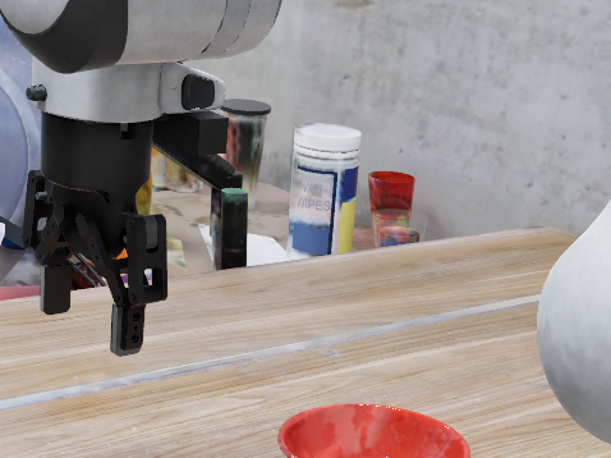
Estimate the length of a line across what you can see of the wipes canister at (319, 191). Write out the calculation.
Actual size ≈ 10.3 cm
Endpoints: (291, 190), (356, 194)
Apparent size = √((356 − 291)² + (194 − 190)²) = 65 px
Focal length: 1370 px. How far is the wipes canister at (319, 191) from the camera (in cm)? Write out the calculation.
Depth = focal length × actual size / apparent size = 1370 × 10.3 / 65 = 217.1 cm
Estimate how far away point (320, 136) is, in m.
2.12
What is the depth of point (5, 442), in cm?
122.3
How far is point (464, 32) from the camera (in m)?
2.18
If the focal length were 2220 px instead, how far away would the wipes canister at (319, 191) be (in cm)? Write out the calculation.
Depth = focal length × actual size / apparent size = 2220 × 10.3 / 65 = 351.8 cm
